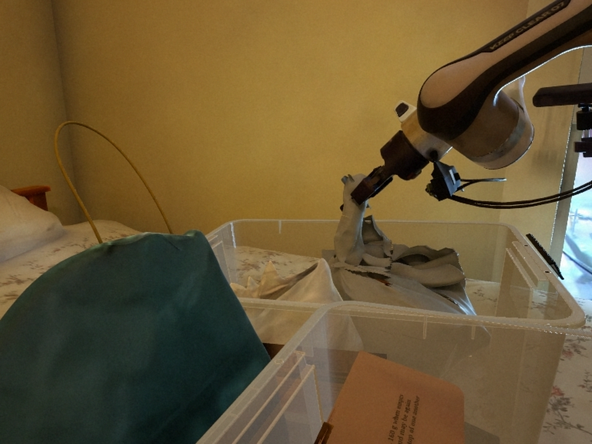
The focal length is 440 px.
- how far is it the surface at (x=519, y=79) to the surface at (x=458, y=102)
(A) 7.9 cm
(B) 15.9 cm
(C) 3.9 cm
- B
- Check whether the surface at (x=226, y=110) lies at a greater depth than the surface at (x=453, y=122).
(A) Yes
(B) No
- A
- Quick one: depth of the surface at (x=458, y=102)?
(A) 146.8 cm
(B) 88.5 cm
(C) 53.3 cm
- C
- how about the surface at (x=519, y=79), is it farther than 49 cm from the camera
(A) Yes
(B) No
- A
